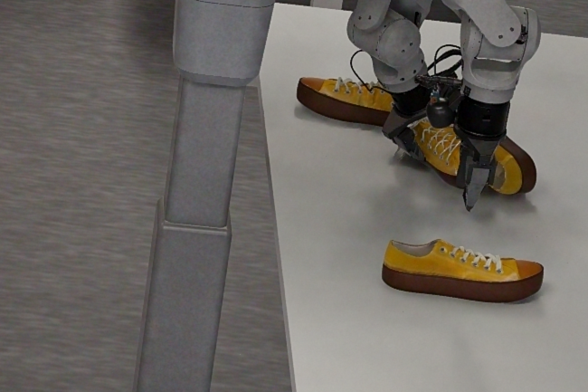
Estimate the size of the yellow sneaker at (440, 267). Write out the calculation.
Actual span ≈ 23.5 cm
Edges: (383, 260), (542, 281)
Span in pixels = √((542 − 383)² + (281 − 260)²) = 160 px
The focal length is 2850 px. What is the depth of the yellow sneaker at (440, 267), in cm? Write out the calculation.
Depth = focal length × actual span ÷ span in pixels = 2850 × 23.5 ÷ 160 = 418.6 cm
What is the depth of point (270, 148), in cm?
454.8
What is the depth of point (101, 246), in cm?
594.9
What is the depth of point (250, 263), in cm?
597.9
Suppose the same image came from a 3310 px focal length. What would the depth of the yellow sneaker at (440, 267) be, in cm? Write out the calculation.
Depth = focal length × actual span ÷ span in pixels = 3310 × 23.5 ÷ 160 = 486.2 cm
